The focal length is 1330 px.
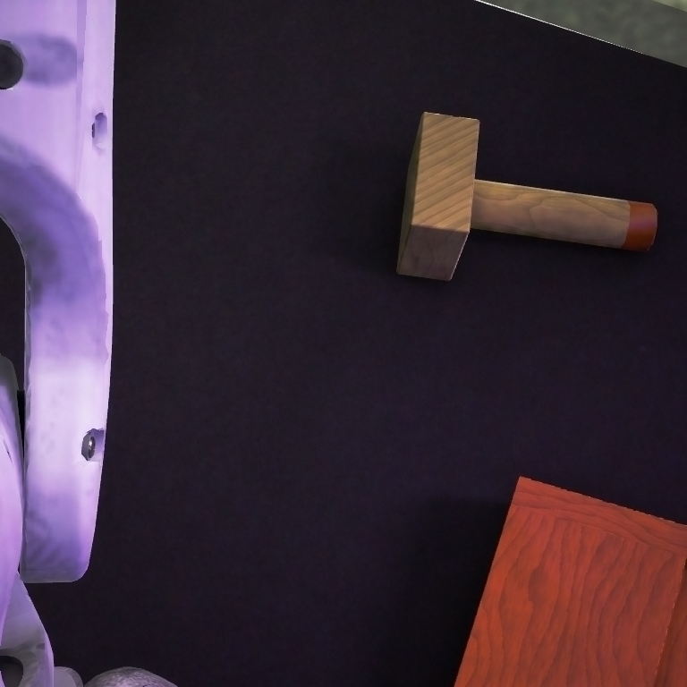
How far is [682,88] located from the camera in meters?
0.598

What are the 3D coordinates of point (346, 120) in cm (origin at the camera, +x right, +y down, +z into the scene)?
(0.1, -10.3, 61.5)

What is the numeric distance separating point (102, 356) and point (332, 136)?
370 millimetres

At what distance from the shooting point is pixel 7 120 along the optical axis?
226 mm

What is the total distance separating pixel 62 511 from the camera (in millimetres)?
255

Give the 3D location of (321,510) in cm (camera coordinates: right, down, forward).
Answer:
(-0.9, 6.9, 55.0)

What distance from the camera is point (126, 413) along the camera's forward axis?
0.577 m

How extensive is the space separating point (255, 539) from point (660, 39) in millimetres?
1069

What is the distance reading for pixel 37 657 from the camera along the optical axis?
29.3cm

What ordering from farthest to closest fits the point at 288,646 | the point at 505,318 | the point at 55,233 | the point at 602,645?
the point at 505,318 > the point at 288,646 > the point at 602,645 > the point at 55,233

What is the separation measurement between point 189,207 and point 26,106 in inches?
15.08

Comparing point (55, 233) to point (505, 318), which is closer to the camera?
point (55, 233)

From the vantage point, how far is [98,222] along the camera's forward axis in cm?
24.4

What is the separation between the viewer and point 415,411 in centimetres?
56.0

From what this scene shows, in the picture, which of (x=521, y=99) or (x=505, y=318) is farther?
(x=521, y=99)

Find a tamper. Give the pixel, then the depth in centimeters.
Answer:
[444, 213], 53.2 centimeters

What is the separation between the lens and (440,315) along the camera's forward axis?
1.884 ft

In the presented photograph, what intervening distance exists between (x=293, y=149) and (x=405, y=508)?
0.581 feet
